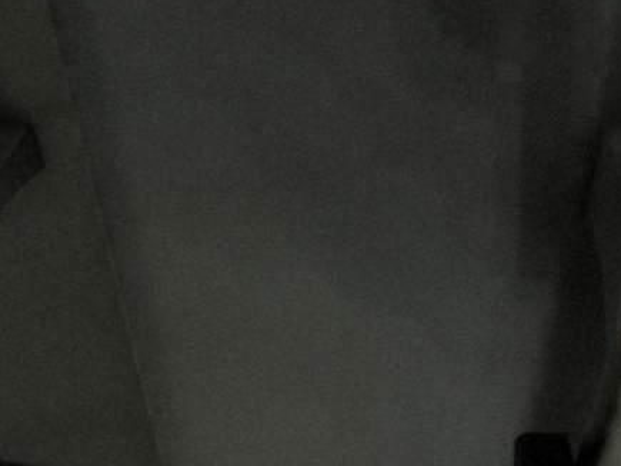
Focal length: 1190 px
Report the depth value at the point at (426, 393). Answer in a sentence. The point at (426, 393) sits about 19.6 cm away.
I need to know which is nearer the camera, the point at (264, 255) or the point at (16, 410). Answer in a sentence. It looks like the point at (264, 255) is nearer.
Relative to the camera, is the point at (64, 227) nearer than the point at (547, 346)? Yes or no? No.
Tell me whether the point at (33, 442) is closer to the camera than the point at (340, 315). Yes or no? No.
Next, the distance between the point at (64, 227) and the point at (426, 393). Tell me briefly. About 20.0 cm, straight-line.
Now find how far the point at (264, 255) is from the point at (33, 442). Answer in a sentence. The distance is about 33.4 cm.
